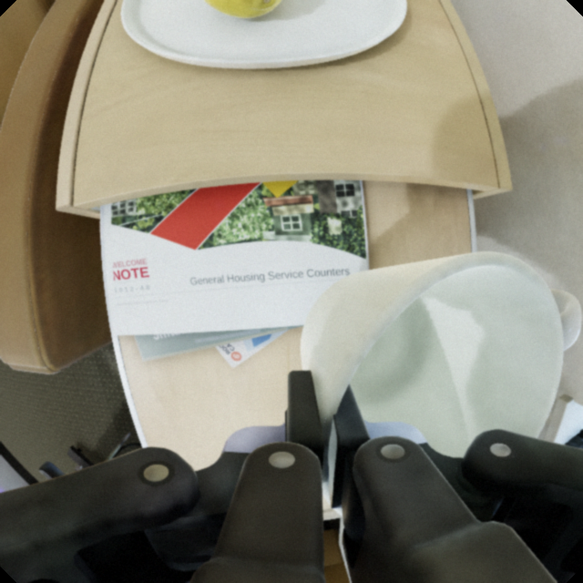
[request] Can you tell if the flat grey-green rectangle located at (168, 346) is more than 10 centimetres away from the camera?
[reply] Yes
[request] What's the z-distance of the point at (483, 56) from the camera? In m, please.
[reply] Approx. 0.229 metres
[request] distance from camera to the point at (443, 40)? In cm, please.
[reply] Approx. 16.2 centimetres
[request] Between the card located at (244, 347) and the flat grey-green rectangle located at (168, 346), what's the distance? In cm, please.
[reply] Approx. 6.3 centimetres
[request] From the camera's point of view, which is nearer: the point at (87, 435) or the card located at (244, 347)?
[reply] The card located at (244, 347)
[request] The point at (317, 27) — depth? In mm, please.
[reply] Approx. 149 millimetres
